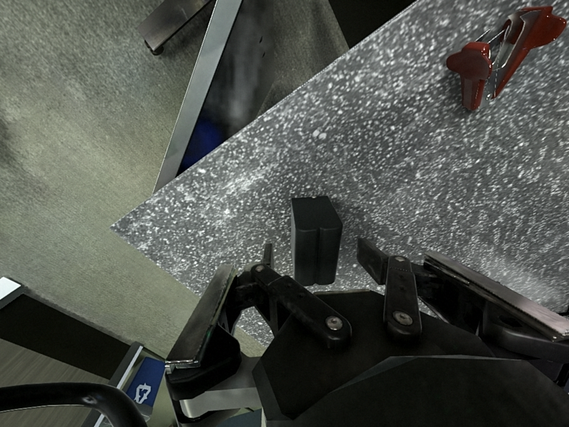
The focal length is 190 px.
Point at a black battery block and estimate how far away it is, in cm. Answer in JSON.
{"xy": [313, 253], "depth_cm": 16.5}
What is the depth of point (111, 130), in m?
0.930
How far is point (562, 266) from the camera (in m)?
0.277
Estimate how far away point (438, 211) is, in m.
0.223
